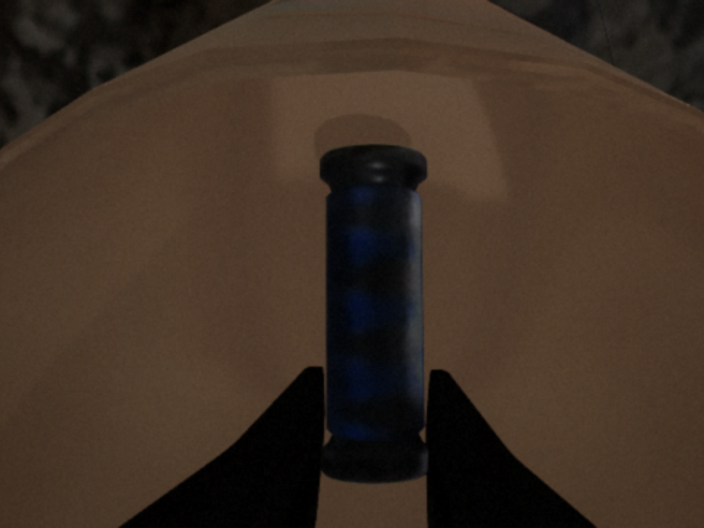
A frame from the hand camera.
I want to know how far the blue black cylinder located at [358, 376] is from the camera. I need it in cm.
Close to 10.5 cm.
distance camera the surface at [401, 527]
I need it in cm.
13.7 cm from the camera.
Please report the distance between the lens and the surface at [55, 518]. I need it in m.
Its depth is about 0.081 m.
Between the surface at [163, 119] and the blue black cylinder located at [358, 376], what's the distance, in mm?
Around 51 mm.
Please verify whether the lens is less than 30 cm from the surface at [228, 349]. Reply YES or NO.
YES
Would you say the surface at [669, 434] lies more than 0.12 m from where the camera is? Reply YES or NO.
NO
